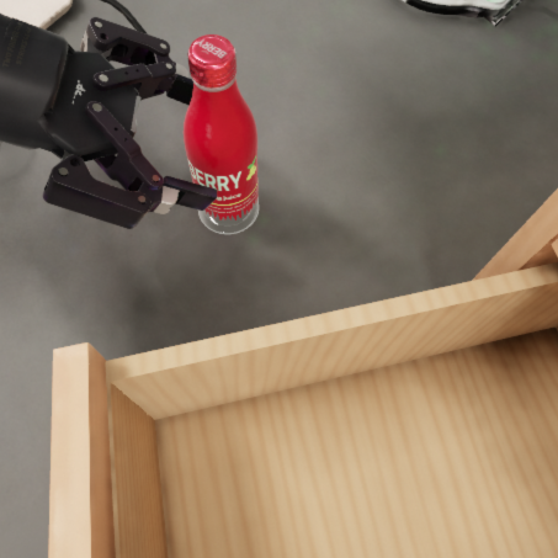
[INFO] the red bottle located at (219, 112) depth value: 0.31 m.
[INFO] far object point (398, 104) vs point (311, 556): Point (398, 104).
[INFO] point (398, 521) camera range: 0.34 m.
[INFO] distance camera to point (306, 488): 0.35 m.
